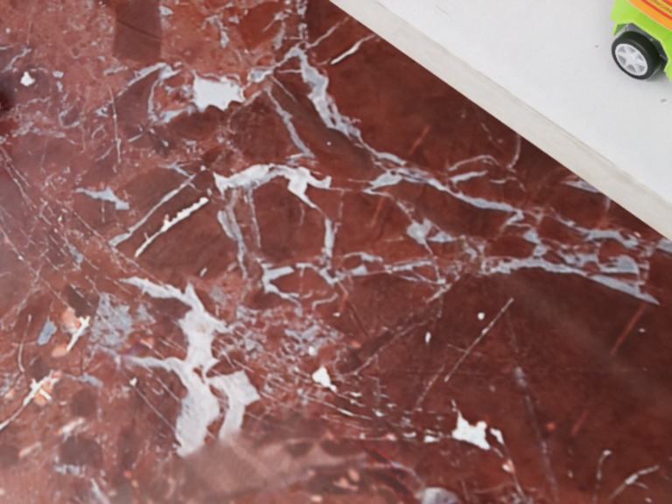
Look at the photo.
The spot at [604, 464] appears at a camera distance of 0.24m.
Comparing the spot at [178, 353] with the spot at [140, 38], the object at greater depth is the spot at [140, 38].
The spot at [235, 245] lies at roughly 0.28m from the camera.
